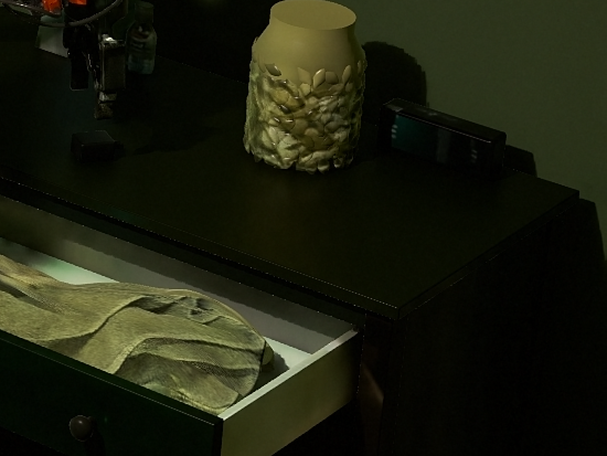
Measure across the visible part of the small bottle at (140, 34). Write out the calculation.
Actual span ≈ 9.3 cm
Opposite edges: (140, 1), (140, 73)
Span in pixels = 73 - 1 = 72 px
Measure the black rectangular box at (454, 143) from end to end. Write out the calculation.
Actual span ≈ 16.2 cm
Opposite edges: (378, 119), (503, 159)
Span in pixels = √((503 - 378)² + (159 - 119)²) = 131 px
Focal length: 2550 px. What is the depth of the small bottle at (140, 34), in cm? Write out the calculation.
Depth = focal length × actual span / span in pixels = 2550 × 9.3 / 72 = 329.4 cm
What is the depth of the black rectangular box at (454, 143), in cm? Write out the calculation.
Depth = focal length × actual span / span in pixels = 2550 × 16.2 / 131 = 315.3 cm
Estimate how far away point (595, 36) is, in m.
2.997
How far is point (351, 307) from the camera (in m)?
2.764
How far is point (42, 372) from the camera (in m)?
2.661
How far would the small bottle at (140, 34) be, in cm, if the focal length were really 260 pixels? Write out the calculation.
Depth = focal length × actual span / span in pixels = 260 × 9.3 / 72 = 33.6 cm
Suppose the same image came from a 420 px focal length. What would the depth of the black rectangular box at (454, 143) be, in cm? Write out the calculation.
Depth = focal length × actual span / span in pixels = 420 × 16.2 / 131 = 51.9 cm
